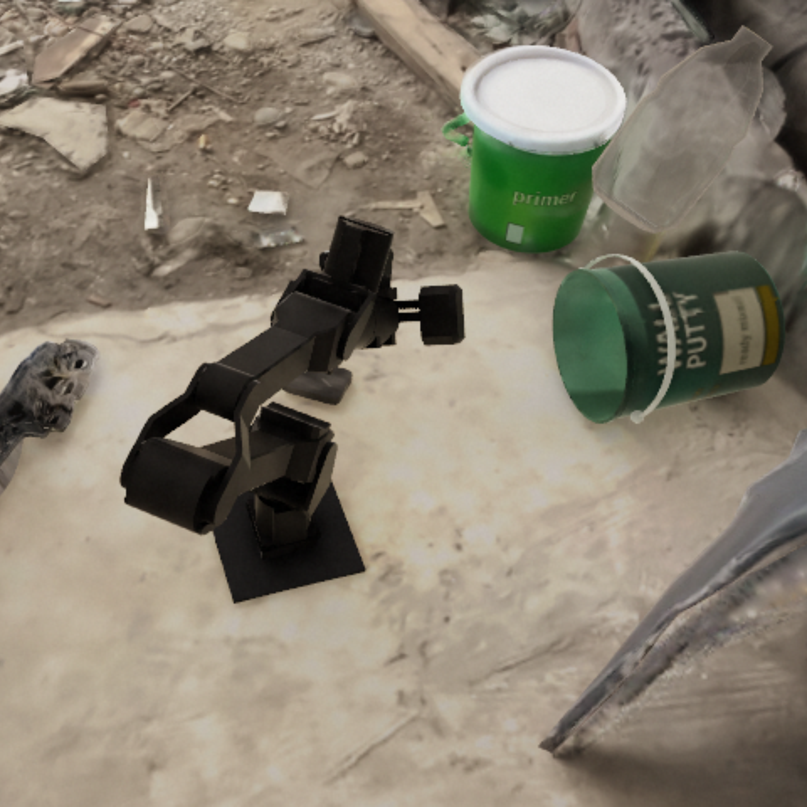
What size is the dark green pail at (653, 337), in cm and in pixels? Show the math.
True size ≈ 26.4 cm
Edges: (553, 340), (784, 334)
Size in pixels = √((784 − 553)² + (340 − 334)²) = 231 px
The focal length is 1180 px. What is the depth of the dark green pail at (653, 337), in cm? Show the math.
Distance = focal length × true size ÷ size in pixels = 1180 × 26.4 ÷ 231 = 134.9 cm
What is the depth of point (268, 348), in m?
0.993
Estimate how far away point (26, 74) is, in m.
1.903
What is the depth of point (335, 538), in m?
1.240
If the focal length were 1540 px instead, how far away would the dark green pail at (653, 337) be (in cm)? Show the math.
Distance = focal length × true size ÷ size in pixels = 1540 × 26.4 ÷ 231 = 176.0 cm
